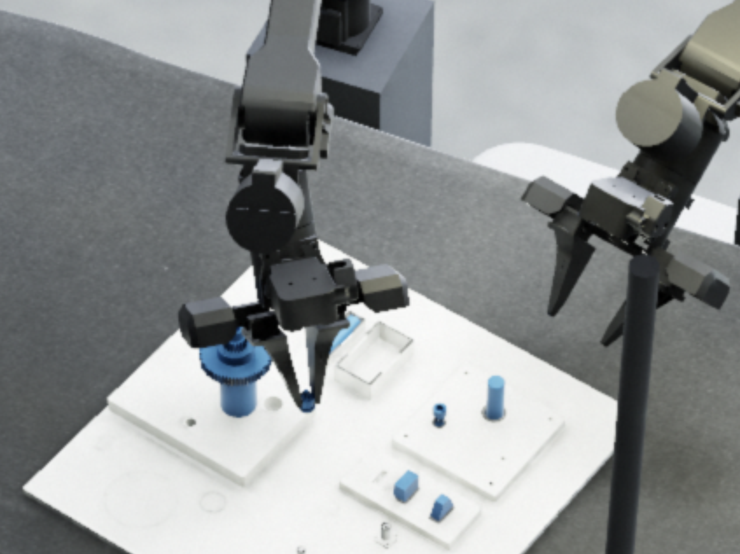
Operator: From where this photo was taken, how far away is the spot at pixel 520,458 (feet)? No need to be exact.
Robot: 11 ft
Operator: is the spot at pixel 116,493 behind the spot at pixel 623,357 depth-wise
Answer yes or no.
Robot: yes
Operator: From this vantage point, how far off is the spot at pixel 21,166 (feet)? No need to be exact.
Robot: 11 ft
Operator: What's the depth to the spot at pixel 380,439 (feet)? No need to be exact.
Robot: 11 ft
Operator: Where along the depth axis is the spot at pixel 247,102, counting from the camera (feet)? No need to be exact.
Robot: 10 ft
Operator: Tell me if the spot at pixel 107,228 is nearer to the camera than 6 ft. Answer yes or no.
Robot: no
